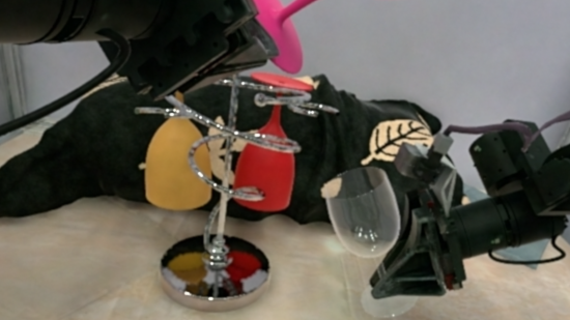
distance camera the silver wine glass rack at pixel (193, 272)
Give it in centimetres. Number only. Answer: 49.5
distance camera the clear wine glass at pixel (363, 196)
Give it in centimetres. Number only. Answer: 37.9
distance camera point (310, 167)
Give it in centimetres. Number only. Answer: 64.9
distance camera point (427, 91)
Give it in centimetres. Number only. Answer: 89.7
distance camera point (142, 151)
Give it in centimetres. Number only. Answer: 61.3
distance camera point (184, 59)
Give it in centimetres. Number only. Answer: 21.3
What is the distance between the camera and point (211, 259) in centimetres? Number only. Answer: 51.2
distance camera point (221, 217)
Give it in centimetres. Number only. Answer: 49.5
